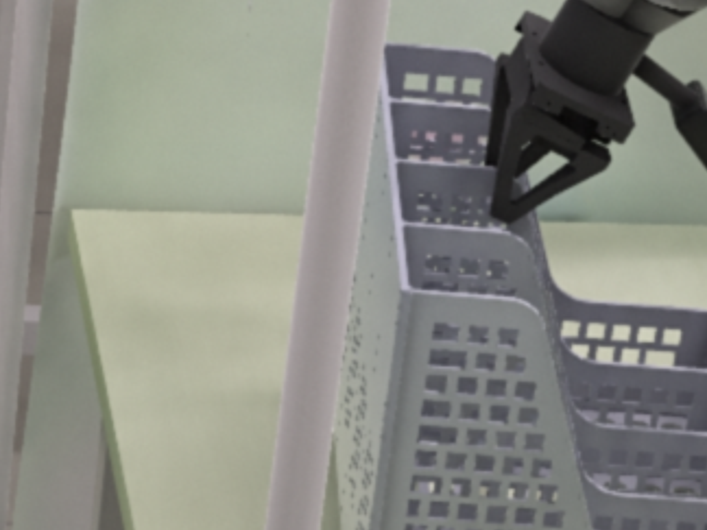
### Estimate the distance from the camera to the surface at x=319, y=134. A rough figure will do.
182 cm.

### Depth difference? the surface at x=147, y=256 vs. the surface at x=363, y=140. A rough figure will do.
114 cm.

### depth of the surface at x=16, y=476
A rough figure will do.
405 cm.

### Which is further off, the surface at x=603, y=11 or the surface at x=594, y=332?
The surface at x=594, y=332.

